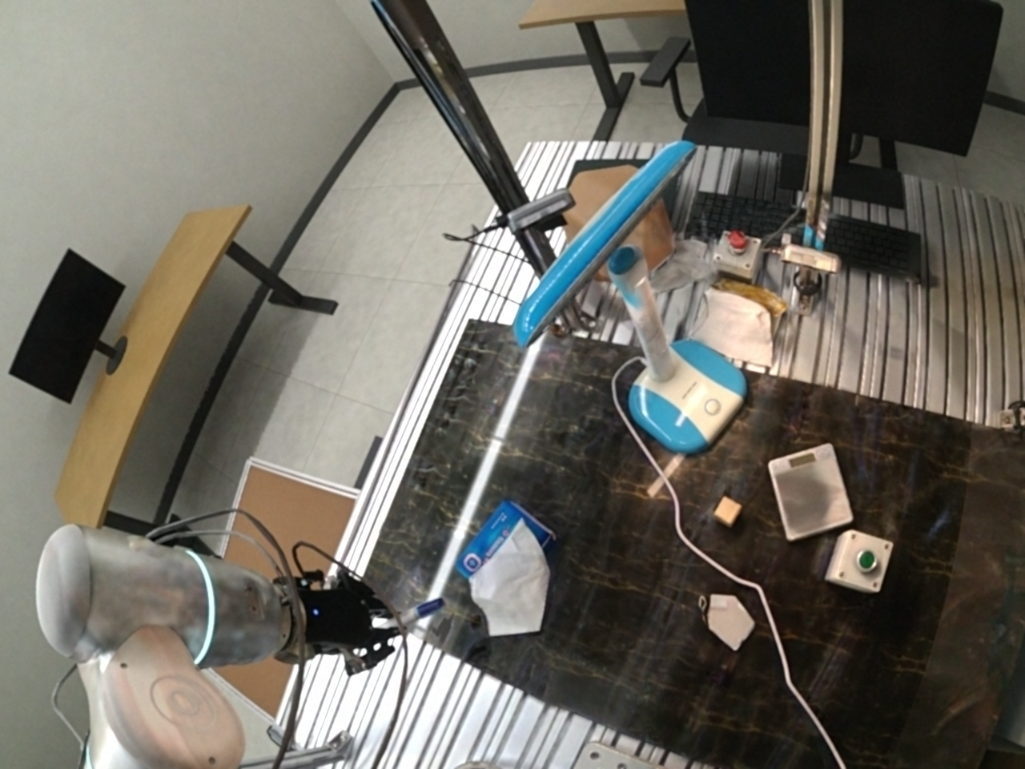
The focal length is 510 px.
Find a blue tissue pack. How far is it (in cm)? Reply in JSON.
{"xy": [503, 572], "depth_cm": 74.0}
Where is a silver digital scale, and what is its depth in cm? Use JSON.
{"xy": [814, 476], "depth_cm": 64.4}
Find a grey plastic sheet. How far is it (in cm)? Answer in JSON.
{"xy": [685, 270], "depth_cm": 85.9}
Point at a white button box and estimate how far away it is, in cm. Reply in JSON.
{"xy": [852, 557], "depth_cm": 53.3}
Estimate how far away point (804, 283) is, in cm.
73.3
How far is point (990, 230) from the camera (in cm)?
65.5
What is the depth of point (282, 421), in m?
2.25
